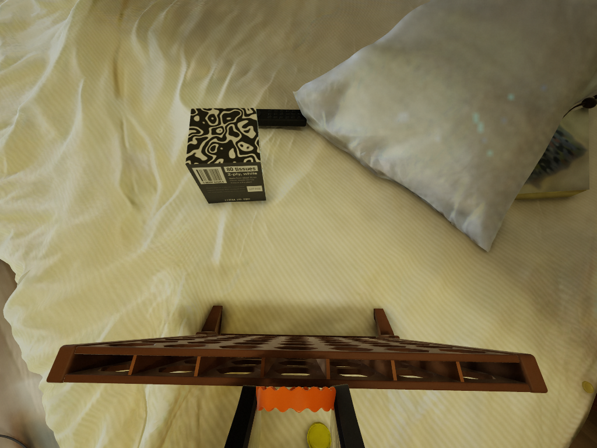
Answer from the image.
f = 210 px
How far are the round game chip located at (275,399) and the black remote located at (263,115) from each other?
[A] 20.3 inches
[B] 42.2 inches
A
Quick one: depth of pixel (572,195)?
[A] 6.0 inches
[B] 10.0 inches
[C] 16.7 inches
C
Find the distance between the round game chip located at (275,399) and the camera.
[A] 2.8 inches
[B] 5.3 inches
A
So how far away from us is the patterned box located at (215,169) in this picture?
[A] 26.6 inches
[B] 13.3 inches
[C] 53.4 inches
B
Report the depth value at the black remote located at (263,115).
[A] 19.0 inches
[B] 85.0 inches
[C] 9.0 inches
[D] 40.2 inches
A
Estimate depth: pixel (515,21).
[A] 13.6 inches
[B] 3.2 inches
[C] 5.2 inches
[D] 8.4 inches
A
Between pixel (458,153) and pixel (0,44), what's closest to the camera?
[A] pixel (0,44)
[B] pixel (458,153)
B
